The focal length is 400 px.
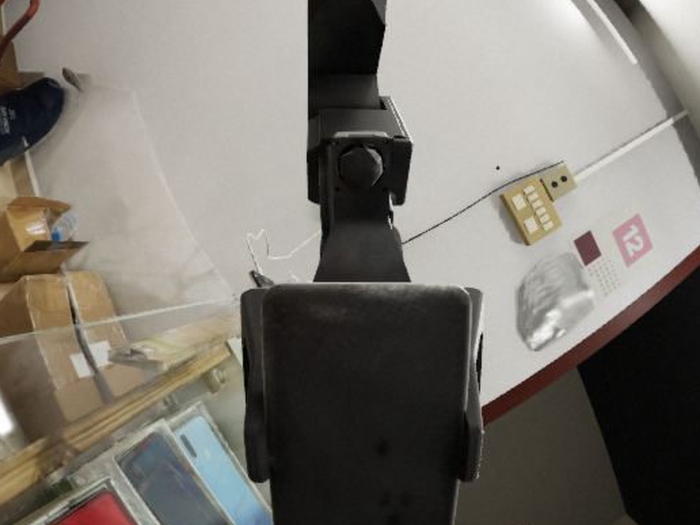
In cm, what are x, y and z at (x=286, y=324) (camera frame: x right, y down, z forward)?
(-1.4, 1.4, 8.6)

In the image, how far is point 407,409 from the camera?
0.279ft

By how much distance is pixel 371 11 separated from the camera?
1.203 ft

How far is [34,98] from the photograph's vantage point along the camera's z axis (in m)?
1.250

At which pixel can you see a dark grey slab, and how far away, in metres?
(338,514), 0.085 metres

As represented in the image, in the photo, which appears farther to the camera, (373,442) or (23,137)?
(23,137)

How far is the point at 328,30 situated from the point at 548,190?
1072mm

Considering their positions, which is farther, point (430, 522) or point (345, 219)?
point (345, 219)

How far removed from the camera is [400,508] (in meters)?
0.085

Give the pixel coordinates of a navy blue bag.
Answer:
(14, 133)

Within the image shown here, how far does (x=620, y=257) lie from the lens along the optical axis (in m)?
1.246

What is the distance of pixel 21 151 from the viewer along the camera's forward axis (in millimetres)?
1254

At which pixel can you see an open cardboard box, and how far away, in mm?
(23, 246), 1003 mm

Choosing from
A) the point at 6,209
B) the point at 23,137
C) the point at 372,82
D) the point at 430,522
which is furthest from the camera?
the point at 23,137

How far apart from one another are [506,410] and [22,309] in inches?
60.28

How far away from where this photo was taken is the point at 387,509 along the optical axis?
8.5 centimetres

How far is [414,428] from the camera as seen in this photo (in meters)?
0.085

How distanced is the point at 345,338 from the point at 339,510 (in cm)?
4.4

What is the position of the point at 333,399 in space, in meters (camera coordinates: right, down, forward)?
(-0.004, 0.030, 0.085)

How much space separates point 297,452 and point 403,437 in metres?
0.025
